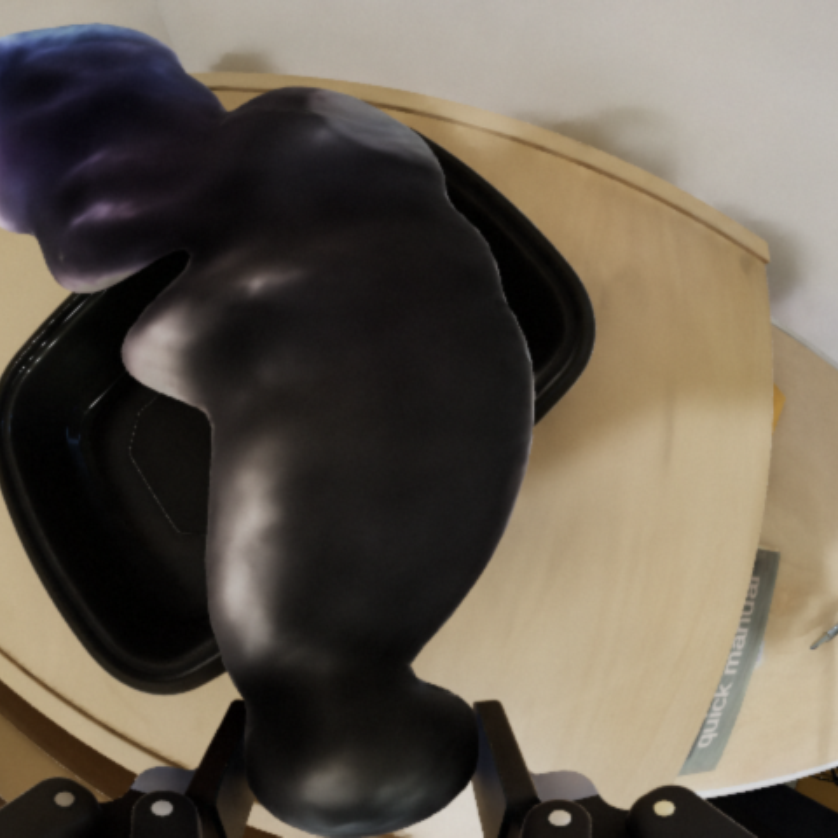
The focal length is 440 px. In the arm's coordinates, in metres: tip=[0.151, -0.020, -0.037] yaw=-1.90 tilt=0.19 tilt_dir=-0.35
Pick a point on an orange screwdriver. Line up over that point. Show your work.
Orange screwdriver: at (816, 645)
Going straight down, the gripper lands at: (370, 655)
Offset right in the image ≈ 0.306 m
Offset up in the image ≈ -0.061 m (measured parallel to the ground, though from here the point appears above the landing spot)
Image right, in the arm's axes = (cos(yaw), sin(yaw)) = (cos(-1.90), sin(-1.90)) = (-0.323, -0.946)
Image up, in the arm's axes = (-sin(yaw), cos(yaw)) = (0.946, -0.323)
Move = offset right × image right + offset up × image up = 0.306 × (-0.323, -0.946) + (-0.061) × (0.946, -0.323) = (-0.157, -0.270) m
Goal = tip + move = (0.151, -0.020) + (-0.157, -0.270) = (-0.006, -0.290) m
Length of the move = √((-0.157)² + (-0.270)²) = 0.312 m
Lined up before moving (within 0.02 m)? 0.312 ≥ 0.02, so no
